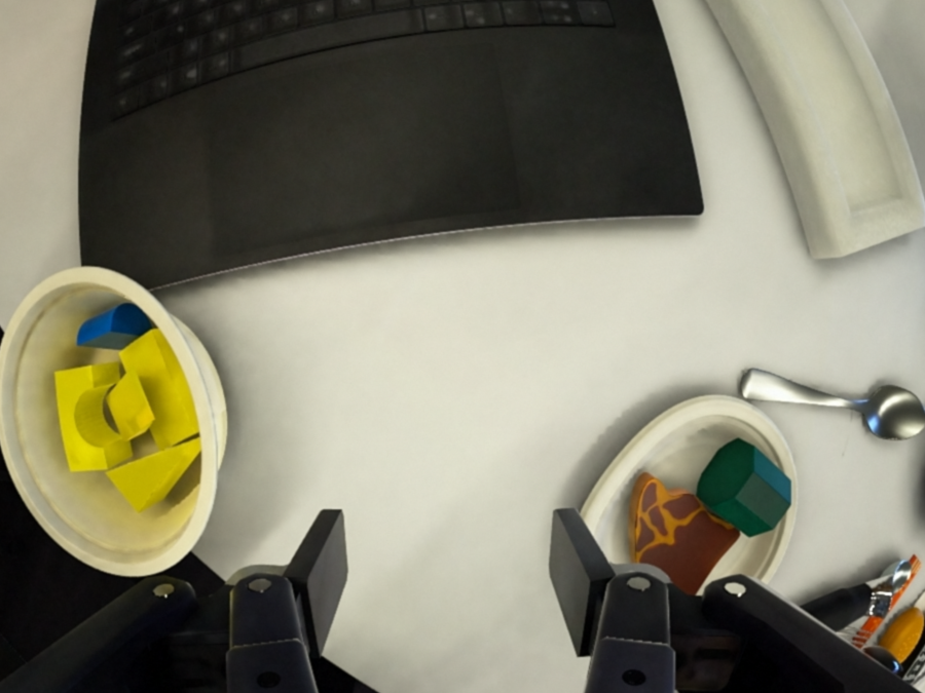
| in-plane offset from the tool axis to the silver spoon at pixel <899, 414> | Right by 32 centimetres, up by 1 centimetre |
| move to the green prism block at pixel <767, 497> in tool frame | Right by 16 centimetres, down by 3 centimetres, forward by 7 centimetres |
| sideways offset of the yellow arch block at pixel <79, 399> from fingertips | Left by 20 centimetres |
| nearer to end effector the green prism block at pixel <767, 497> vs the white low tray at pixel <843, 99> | The green prism block |
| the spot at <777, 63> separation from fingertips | 29 centimetres |
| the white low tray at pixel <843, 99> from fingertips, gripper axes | Right by 26 centimetres, up by 22 centimetres, forward by 10 centimetres |
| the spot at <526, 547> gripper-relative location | Right by 4 centimetres, down by 7 centimetres, forward by 11 centimetres |
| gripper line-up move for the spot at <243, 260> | Left by 10 centimetres, up by 9 centimetres |
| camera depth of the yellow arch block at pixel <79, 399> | 20 centimetres |
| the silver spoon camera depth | 23 centimetres |
